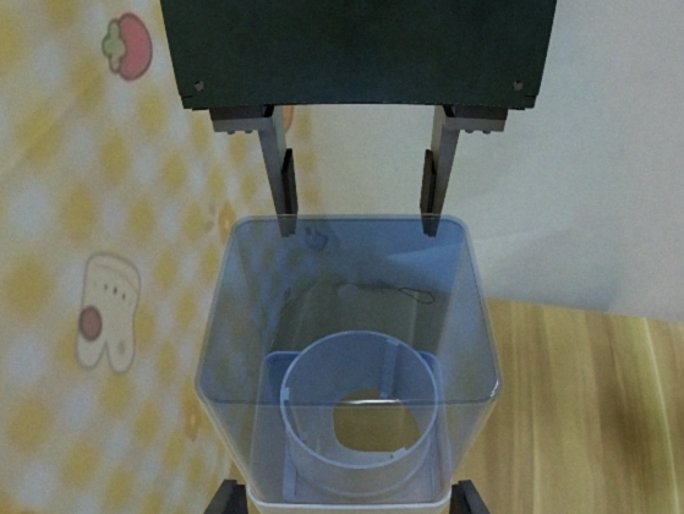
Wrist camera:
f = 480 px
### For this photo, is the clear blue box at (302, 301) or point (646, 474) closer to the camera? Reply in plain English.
In the comparison between the clear blue box at (302, 301) and point (646, 474), the closer to the camera is the clear blue box at (302, 301).

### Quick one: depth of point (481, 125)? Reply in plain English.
Point (481, 125) lies at roughly 19.7 centimeters from the camera.

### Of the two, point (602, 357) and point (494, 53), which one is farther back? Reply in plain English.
Between point (602, 357) and point (494, 53), the more distant from the lens is point (602, 357).

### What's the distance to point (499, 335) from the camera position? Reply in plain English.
Point (499, 335) has a depth from the camera of 53.6 centimeters.

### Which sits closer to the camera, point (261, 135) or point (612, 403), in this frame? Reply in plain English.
In this photo, of point (261, 135) and point (612, 403), the one closer to the camera is point (261, 135).

